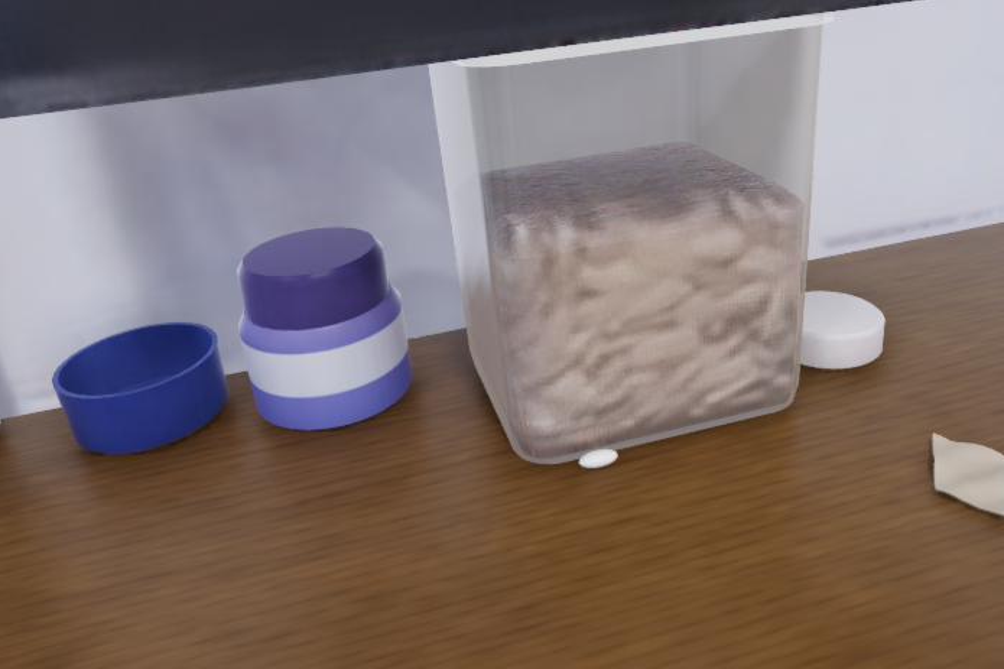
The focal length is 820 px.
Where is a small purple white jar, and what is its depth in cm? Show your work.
Position in the image: (332, 359)
Edge pixels: (250, 376), (408, 345)
Size in pixels = sqrt((408 - 250)**2 + (376 - 345)**2) = 161 px
Actual size ~ 5.4 cm
Depth = focal length * actual size / size in pixels = 820 * 5.4 / 161 = 27.5 cm
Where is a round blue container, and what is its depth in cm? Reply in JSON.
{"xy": [150, 361], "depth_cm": 31.0}
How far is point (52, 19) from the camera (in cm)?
15.8
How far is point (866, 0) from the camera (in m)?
0.17
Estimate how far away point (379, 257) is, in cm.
27.3
